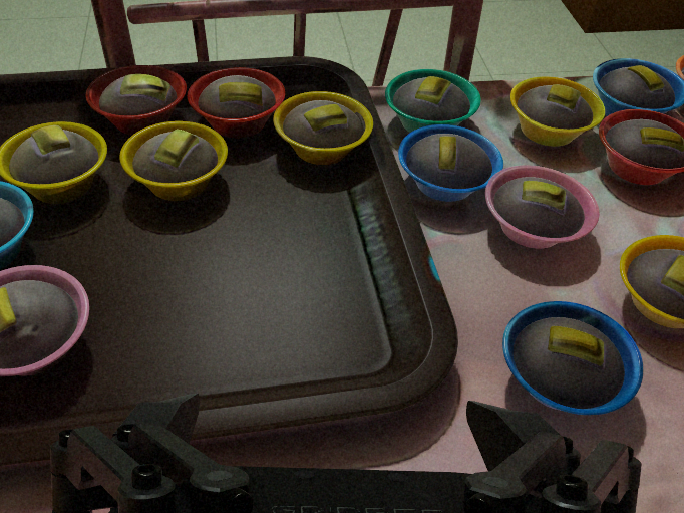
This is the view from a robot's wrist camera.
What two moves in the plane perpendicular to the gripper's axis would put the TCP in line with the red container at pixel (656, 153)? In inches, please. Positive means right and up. 9.9, 4.2
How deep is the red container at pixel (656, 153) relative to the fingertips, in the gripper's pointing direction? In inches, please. 10.6
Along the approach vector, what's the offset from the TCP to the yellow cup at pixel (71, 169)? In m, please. 0.238
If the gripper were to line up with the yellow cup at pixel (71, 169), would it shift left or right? left
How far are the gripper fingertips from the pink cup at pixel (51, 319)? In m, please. 0.205
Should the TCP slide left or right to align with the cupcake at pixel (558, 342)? right
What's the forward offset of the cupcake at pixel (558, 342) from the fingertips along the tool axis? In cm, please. 13.2
